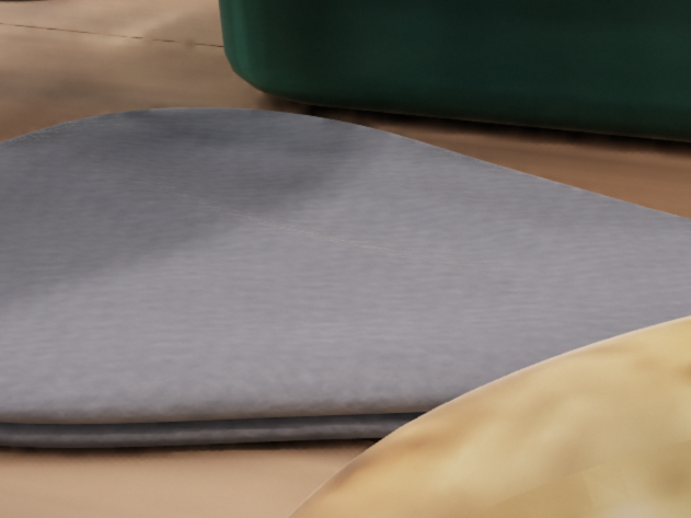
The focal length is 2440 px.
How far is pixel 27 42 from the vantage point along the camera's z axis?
1.599 ft

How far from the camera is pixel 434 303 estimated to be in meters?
0.314

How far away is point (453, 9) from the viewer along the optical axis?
403 millimetres

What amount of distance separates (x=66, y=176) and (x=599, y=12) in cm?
9.0

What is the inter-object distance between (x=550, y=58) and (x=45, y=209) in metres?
0.091

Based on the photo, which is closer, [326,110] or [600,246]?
[600,246]

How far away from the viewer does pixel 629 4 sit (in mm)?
388

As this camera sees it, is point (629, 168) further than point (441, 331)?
Yes

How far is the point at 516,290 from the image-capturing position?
0.317 m

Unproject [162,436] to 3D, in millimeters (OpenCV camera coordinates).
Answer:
(-22, 21, 295)

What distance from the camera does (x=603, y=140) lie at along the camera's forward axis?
0.406 meters

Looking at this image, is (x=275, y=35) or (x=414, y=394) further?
(x=275, y=35)

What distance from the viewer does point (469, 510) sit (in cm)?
21.8

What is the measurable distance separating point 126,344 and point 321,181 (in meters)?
0.067

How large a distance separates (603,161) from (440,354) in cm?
10.7

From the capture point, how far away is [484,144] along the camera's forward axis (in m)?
0.408

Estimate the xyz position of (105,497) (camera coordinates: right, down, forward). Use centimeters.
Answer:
(-2.8, 2.8, 28.5)

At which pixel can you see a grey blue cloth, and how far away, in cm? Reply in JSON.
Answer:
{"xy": [314, 291], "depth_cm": 31.9}
